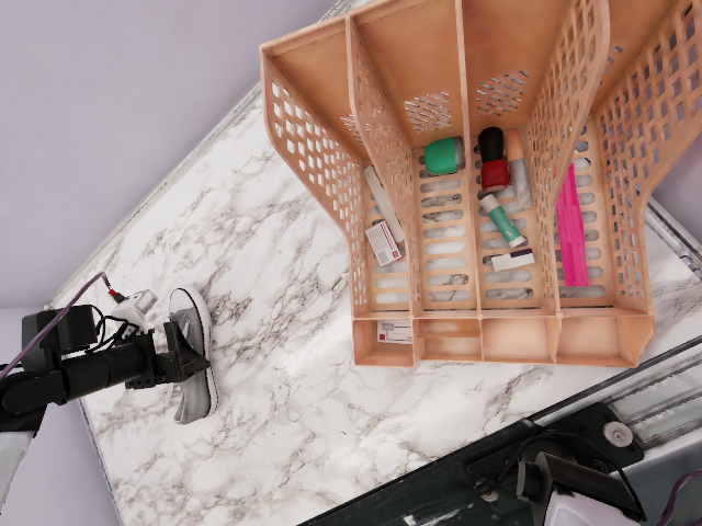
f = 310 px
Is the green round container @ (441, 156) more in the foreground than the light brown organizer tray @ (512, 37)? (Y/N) N.
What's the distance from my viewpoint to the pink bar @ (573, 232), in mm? 401 mm.
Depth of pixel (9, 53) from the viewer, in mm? 409 mm.
